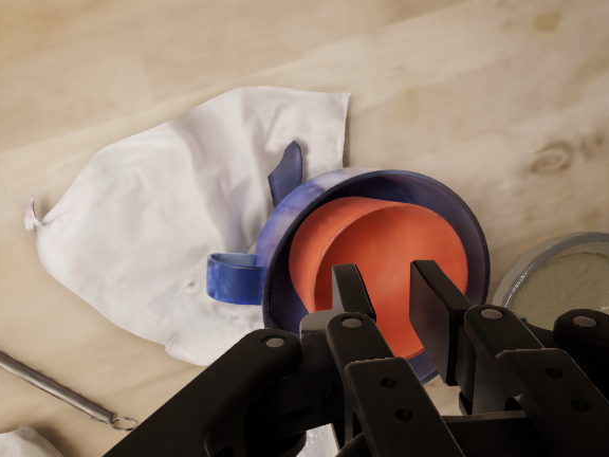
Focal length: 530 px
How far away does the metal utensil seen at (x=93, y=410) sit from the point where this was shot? 10.6 inches
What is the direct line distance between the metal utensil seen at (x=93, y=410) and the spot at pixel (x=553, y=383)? 9.6 inches
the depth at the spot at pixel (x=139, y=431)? 3.5 inches
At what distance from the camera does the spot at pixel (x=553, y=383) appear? 3.6 inches
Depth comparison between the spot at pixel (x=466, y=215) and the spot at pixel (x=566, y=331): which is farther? The spot at pixel (x=466, y=215)
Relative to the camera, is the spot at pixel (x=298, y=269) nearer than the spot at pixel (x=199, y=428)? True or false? False
